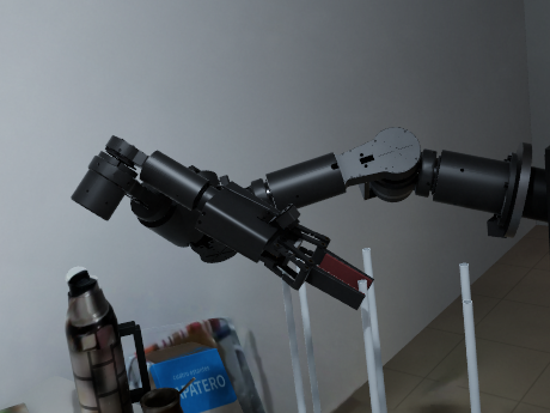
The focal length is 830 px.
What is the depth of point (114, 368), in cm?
159.8
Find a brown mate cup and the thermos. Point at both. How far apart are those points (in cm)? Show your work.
Brown mate cup: pixel (151, 404), depth ≈ 162.0 cm
Thermos: pixel (98, 392), depth ≈ 159.0 cm
Offset across the image ≈ 10.2 cm
Depth offset = 162.0 - 159.0 = 3.0 cm
Straight-line distance = √(offset across the image² + depth offset²) = √(10.2² + 3.0²) = 10.6 cm
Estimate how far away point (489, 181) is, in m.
1.405
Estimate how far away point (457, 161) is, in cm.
142.7
